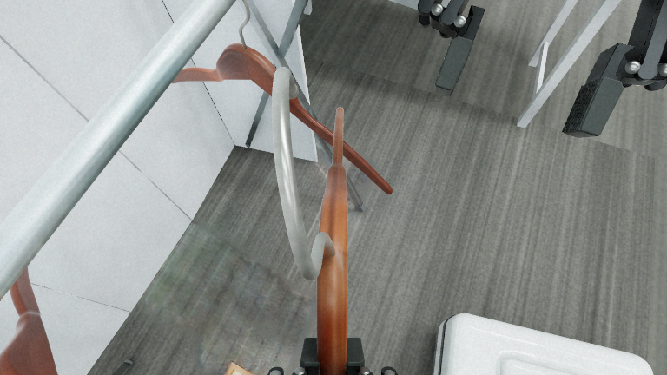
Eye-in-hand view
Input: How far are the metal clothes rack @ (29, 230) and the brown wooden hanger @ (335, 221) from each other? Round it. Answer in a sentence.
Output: In the real scene, the metal clothes rack @ (29, 230) and the brown wooden hanger @ (335, 221) are separated by 20 centimetres, point to point.
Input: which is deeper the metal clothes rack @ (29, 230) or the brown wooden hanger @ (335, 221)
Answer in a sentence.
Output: For the metal clothes rack @ (29, 230) versus the brown wooden hanger @ (335, 221), the deeper object is the metal clothes rack.
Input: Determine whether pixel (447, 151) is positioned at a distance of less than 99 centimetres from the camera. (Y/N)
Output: N.
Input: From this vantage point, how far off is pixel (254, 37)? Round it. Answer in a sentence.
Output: The range from the camera to pixel (254, 37) is 108 centimetres.
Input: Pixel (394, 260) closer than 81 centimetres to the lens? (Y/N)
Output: N.
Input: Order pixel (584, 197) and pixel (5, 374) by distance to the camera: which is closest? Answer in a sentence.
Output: Between pixel (584, 197) and pixel (5, 374), the one closer to the camera is pixel (5, 374).
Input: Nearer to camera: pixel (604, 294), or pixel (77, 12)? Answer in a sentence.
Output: Of pixel (77, 12) and pixel (604, 294), the one nearer the lens is pixel (77, 12).
